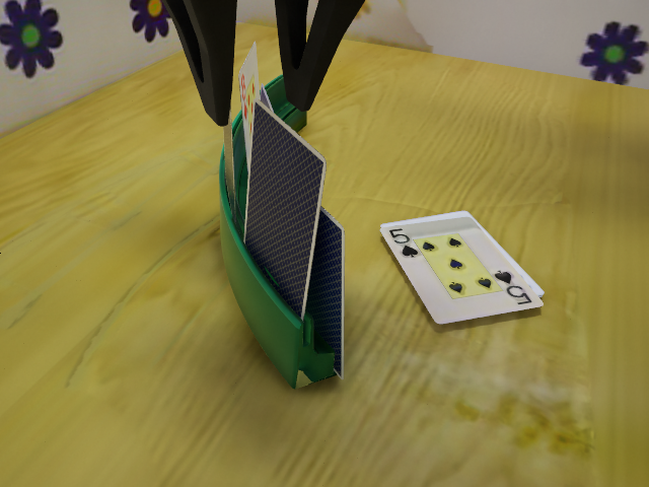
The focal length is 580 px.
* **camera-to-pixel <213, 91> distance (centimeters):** 19.1
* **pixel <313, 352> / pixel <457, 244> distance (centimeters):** 13.4
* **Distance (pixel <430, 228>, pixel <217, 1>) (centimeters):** 22.7
